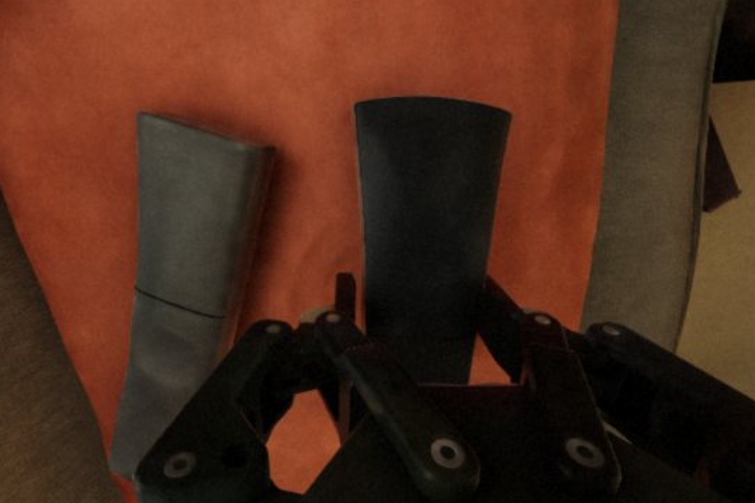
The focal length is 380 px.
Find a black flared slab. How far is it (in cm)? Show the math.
Position in the image: (429, 330)
Endpoints: (360, 233), (490, 243)
Apparent size = √((490 - 360)² + (243 - 233)²) = 130 px
Real size ≈ 4.8 cm
Depth = focal length · real size / apparent size = 380 · 4.8 / 130 = 14.0 cm
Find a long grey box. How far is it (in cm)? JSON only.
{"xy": [198, 203], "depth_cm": 14.6}
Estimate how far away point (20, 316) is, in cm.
23.9
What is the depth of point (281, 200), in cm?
17.1
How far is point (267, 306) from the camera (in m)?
0.19
